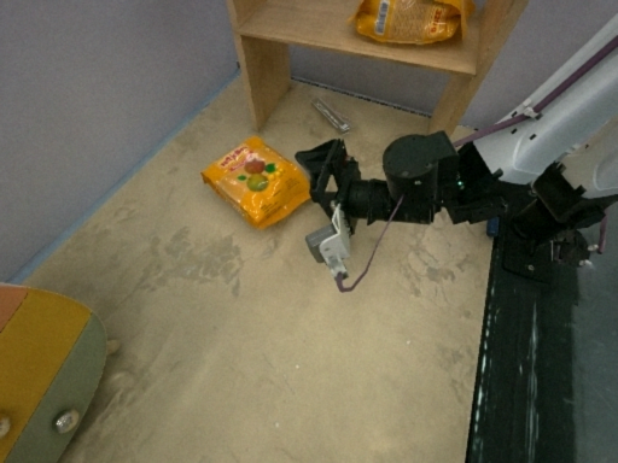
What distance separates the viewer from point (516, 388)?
358 millimetres

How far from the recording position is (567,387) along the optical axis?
35.6 centimetres

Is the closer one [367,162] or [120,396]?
[120,396]

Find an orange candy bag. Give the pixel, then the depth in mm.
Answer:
(248,186), 448 mm

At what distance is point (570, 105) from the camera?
0.22m

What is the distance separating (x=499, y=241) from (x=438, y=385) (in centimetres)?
27.6

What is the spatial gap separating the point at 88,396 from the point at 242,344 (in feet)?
0.62

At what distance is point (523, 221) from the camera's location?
17.66 inches

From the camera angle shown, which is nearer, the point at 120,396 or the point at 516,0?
the point at 516,0

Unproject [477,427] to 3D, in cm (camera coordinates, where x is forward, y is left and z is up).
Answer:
(33.6, -21.5, -25.1)

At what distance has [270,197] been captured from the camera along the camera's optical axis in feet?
1.46

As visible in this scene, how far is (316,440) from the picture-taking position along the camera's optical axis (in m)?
0.33

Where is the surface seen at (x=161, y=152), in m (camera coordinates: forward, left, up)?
(0.577, 0.325, 0.174)

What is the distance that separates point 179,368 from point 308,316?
19.5 centimetres

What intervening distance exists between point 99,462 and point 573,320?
679mm

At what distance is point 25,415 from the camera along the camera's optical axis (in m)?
0.26

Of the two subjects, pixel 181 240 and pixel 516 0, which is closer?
pixel 516 0

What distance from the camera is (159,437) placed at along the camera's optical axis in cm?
33.0

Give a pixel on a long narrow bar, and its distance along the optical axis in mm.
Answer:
[326,110], 625 mm
